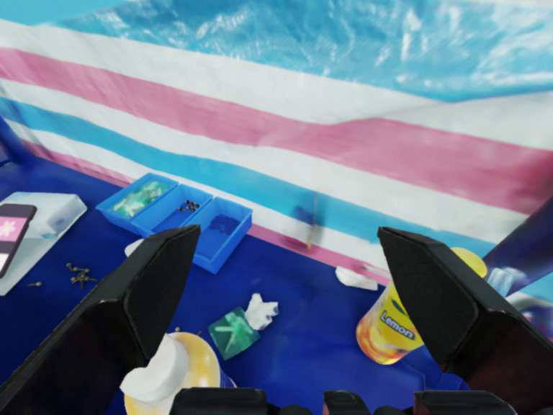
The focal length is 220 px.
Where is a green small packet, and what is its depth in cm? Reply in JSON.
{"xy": [230, 335], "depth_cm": 31.3}
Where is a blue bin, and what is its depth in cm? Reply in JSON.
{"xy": [212, 245], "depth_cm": 42.9}
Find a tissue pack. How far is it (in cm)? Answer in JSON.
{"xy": [63, 210], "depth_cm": 44.1}
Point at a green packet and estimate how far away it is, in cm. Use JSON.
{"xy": [131, 199], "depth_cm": 46.9}
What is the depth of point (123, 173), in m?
0.614
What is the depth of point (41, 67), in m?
0.502
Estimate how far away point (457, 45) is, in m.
0.203
